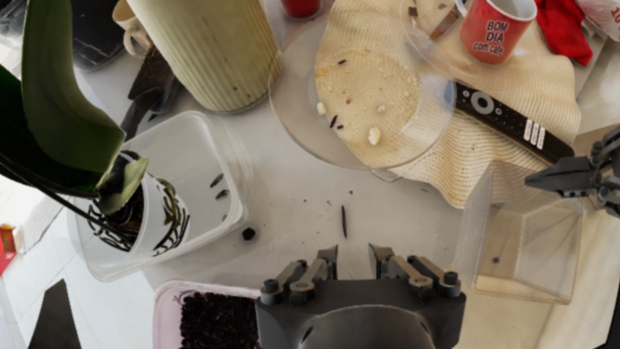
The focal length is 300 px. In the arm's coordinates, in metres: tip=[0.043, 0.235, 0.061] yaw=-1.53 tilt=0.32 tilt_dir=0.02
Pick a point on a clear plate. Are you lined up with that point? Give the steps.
Clear plate: pixel (356, 35)
Where the gripper would land: (349, 248)
Error right in the picture ≈ 0.022 m
Error up in the picture ≈ 0.272 m
Picture right, in the arm's axes = (cos(yaw), sin(yaw)) = (cos(-1.53), sin(-1.53)) = (0.041, -0.999)
Picture up, in the arm's axes = (-sin(yaw), cos(yaw)) = (0.999, 0.041)
Move = error right × picture right + error up × picture up = 0.022 × (0.041, -0.999) + 0.272 × (0.999, 0.041) = (0.273, -0.011) m
New position = tip + move = (0.043, 0.235) + (0.273, -0.011) = (0.316, 0.224) m
Distance to move = √(0.273² + (-0.011)²) = 0.273 m
Lined up (within 0.02 m)? 0.273 ≥ 0.02, so no
